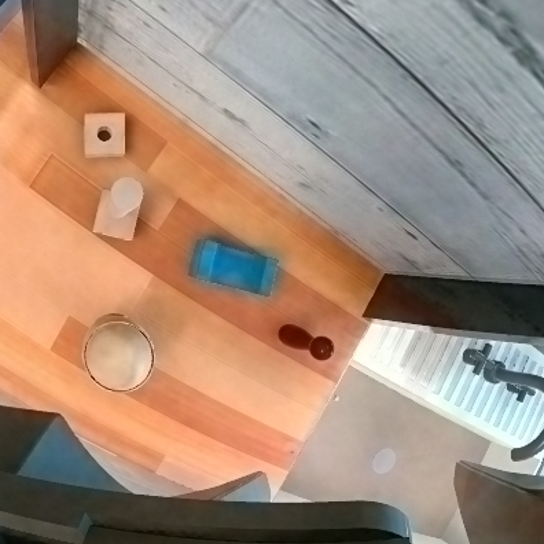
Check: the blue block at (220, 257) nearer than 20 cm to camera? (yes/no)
No
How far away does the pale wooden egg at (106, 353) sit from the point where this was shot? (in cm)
About 29.0 cm
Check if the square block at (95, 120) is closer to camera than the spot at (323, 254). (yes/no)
Yes
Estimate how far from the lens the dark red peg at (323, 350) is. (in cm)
About 34.2 cm
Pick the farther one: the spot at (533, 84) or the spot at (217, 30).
The spot at (217, 30)
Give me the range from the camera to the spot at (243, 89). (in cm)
About 26.5 cm
